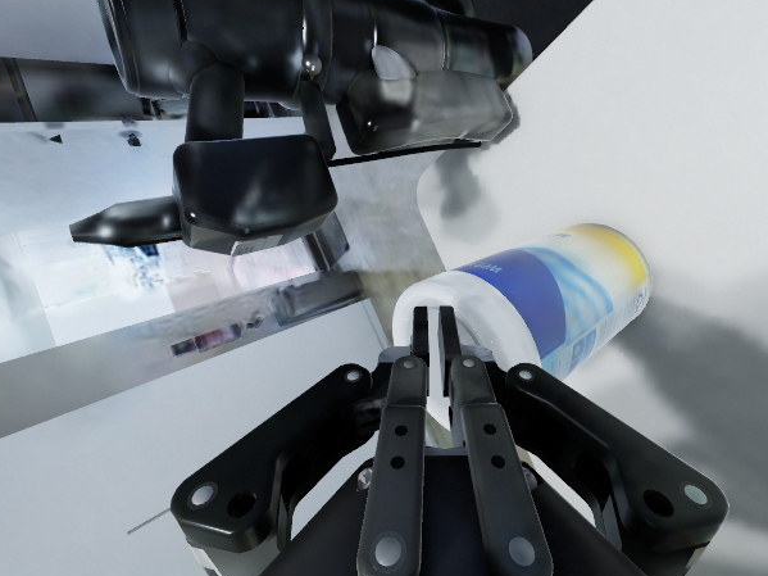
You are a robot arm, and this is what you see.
**Would the gripper still be short of the surface at column 523, row 150 after advancing 0.1 meters in the direction it points?**
yes

**I'd like the distance from the camera to the surface at column 376, row 3. In m, please.**
Approximately 0.247 meters.

**how much do i slide the jaws over and up or down so they're lined up on the surface at column 376, row 3
In m, please.**
Adjust 0.038 meters left and 0.156 meters up.

**How far from the tips of my gripper is the surface at column 732, row 436 in m?**
0.312 meters away.

**aligned with the surface at column 523, row 150 within 0.05 meters?**
no

